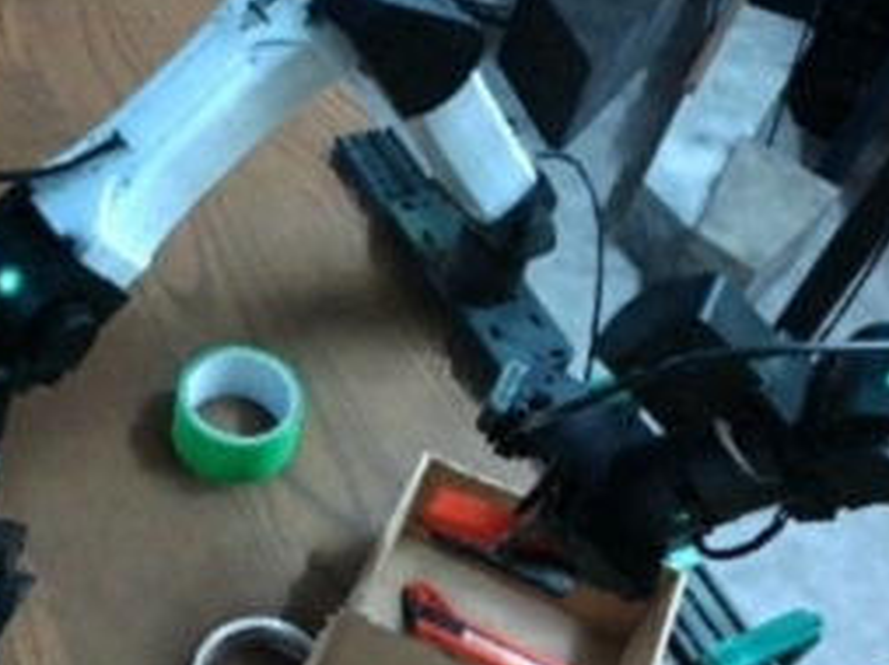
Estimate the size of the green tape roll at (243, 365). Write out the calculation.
True size ≈ 10.2 cm
Opposite edges: (225, 482), (248, 346)
Size in the image = √((248 − 225)² + (482 − 346)²) = 138 px
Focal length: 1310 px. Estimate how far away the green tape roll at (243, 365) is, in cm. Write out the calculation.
Distance = focal length × true size / size in the image = 1310 × 10.2 / 138 = 96.8 cm
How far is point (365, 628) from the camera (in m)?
0.80
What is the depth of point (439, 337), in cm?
108.1
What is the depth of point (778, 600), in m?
1.91
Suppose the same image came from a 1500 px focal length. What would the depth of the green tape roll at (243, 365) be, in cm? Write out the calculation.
Distance = focal length × true size / size in the image = 1500 × 10.2 / 138 = 110.9 cm
